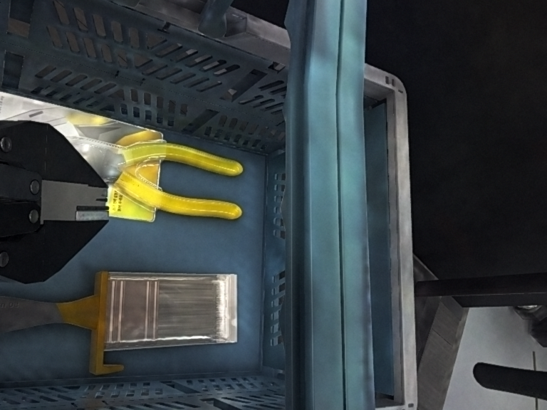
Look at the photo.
(1) Work out how far the paintbrush at [214, 302] is from the camera's viewpoint.
a. 2908 mm b. 687 mm c. 334 mm d. 1413 mm
Solution: c
(2) What is the depth separation between point [58, 269] and point [250, 28], the farther of the two?
a. 92 mm b. 299 mm c. 166 mm d. 541 mm
Solution: a
(3) Who's farther from the camera here, point [481, 23] or point [47, 67]?
a. point [481, 23] b. point [47, 67]
Solution: b
(4) Camera-to-point [21, 204] range?
a. 115 mm b. 237 mm c. 27 mm d. 56 mm
Solution: a
(5) Which one is closer up, point [322, 45] or point [545, 216]?
a. point [545, 216] b. point [322, 45]
Solution: b
(6) In the actual world, the paintbrush at [214, 302] is how far from point [47, 67]?
a. 336 mm b. 204 mm
Solution: b
